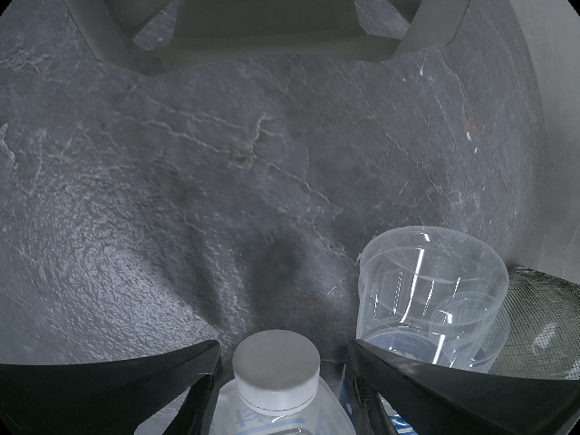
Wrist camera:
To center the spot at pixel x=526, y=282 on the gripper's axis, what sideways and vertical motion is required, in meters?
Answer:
0.270 m right, 0.025 m down
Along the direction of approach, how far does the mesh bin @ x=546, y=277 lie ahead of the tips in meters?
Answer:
0.081 m
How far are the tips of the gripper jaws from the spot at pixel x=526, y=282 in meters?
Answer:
0.286 m
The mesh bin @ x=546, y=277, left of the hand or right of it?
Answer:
right
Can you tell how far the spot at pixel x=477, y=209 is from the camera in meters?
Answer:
0.146 m
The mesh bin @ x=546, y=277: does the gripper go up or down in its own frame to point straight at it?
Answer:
down
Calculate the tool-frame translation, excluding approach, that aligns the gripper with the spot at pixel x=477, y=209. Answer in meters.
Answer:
0.144 m right, 0.055 m up
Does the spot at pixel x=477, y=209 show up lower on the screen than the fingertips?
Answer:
no
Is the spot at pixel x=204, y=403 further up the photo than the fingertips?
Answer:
no
